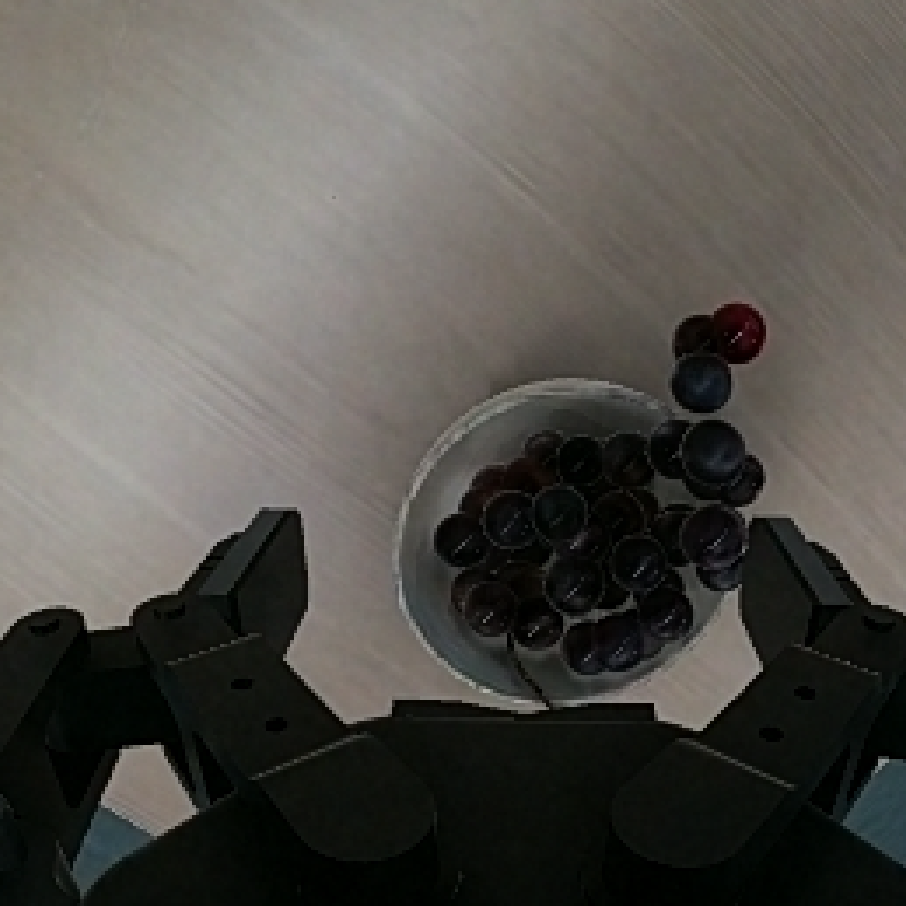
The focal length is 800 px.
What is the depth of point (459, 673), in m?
0.272
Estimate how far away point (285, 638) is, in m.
0.140
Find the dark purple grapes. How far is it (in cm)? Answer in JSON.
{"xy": [519, 529], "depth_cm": 25.1}
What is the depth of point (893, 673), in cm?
9.2
